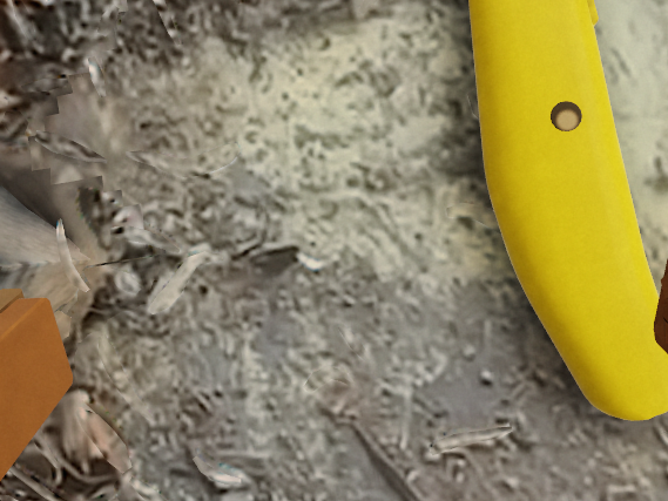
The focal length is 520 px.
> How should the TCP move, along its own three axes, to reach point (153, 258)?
left by 5.5 cm, down by 2.8 cm, forward by 7.9 cm
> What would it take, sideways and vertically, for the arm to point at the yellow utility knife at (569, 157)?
right by 4.9 cm, up by 0.5 cm
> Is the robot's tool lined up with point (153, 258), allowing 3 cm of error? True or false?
false
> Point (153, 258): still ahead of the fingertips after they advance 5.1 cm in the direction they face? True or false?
true
